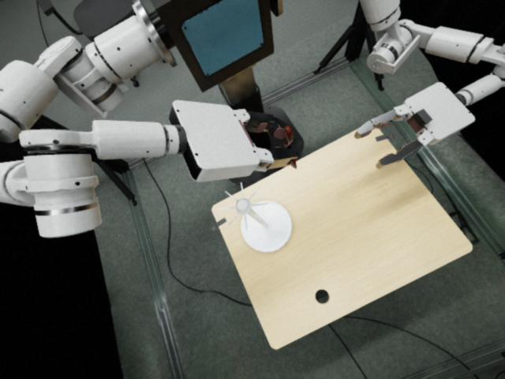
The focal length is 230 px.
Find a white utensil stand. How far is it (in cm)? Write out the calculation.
Pixel: (261, 231)
Edges: (241, 231), (271, 200)
Size in pixels = √((271 - 241)² + (231 - 200)²) = 43 px
True size ≈ 17.8 cm
Depth = focal length × true size / size in pixels = 230 × 17.8 / 43 = 95.2 cm
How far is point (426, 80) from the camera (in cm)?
163.0
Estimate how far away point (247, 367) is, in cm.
134.5
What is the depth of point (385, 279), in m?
0.807
